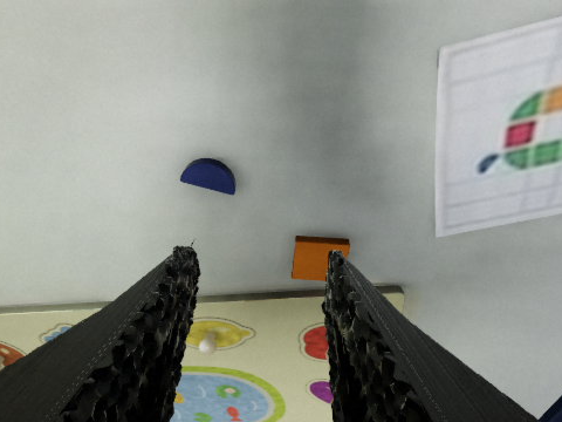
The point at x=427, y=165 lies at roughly 0.137 metres from the camera.
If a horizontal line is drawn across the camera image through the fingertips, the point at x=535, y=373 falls below it.
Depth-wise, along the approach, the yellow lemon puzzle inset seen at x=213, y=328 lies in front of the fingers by 0.049 metres.
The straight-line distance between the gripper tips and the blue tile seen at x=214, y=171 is 0.053 metres.
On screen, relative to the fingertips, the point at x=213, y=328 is lower.
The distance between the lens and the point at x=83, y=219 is 0.163 metres.
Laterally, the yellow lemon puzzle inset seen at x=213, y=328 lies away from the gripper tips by 0.032 metres left.
